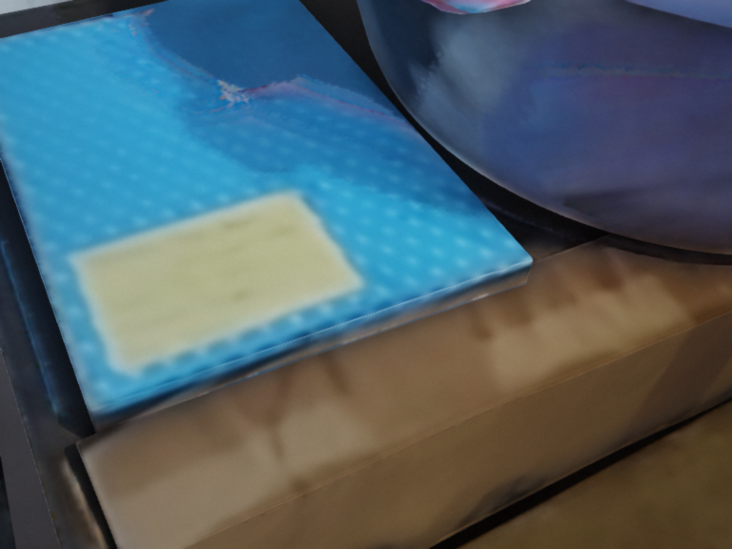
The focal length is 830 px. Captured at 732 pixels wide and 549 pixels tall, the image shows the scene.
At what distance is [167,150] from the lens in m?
0.34

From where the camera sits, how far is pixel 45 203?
1.031 feet

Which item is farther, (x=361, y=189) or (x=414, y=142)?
(x=414, y=142)

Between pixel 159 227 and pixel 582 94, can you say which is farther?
pixel 159 227

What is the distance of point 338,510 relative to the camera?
28.0 cm

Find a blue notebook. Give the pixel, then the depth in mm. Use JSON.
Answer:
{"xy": [173, 283], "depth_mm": 290}

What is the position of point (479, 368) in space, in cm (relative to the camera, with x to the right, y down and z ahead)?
(4.0, 3.3, 29.2)

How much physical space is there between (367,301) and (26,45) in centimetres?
21.8

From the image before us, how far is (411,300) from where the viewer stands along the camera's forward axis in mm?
291

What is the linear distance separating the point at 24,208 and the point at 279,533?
0.507ft

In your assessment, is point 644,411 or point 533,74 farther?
point 644,411

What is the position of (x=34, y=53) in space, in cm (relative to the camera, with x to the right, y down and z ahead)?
(-15.2, -10.1, 38.0)

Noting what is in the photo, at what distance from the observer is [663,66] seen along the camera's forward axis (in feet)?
0.81

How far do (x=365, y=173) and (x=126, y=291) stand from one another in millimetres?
107

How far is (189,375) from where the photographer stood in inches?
10.41

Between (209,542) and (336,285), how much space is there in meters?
0.10

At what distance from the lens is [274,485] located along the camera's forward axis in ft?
0.85

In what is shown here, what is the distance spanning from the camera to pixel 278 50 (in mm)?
393
